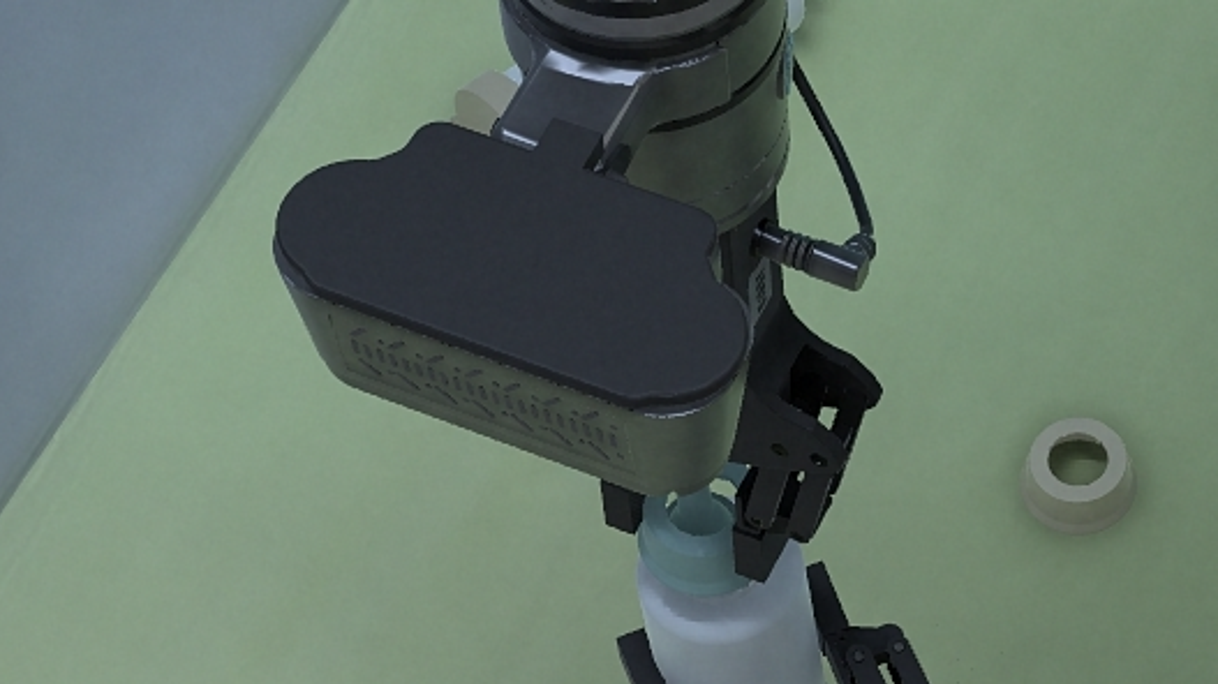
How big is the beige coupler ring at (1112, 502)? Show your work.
Physical span ≈ 3.6 cm
Edge pixels: (1019, 477), (1137, 477)
Apparent span = 1137 - 1019 = 118 px
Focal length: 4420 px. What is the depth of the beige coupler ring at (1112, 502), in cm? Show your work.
Depth = focal length * physical span / apparent span = 4420 * 3.6 / 118 = 134.8 cm
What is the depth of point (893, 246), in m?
1.397
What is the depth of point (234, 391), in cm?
140.3
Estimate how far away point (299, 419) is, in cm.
139.5
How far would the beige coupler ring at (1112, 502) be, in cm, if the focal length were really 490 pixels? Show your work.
Depth = focal length * physical span / apparent span = 490 * 3.6 / 118 = 14.9 cm
